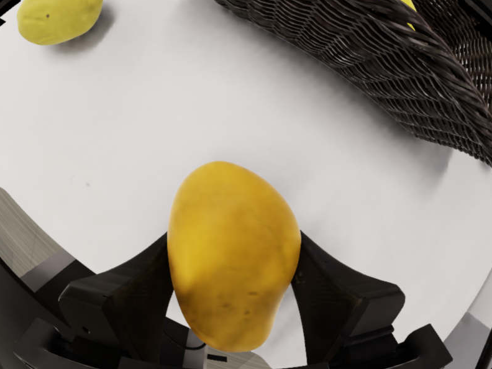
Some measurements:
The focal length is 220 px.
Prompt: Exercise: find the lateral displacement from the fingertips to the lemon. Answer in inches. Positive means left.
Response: 4.7

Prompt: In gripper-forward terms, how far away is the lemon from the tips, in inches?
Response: 0.8

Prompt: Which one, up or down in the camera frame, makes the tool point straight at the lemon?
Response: up

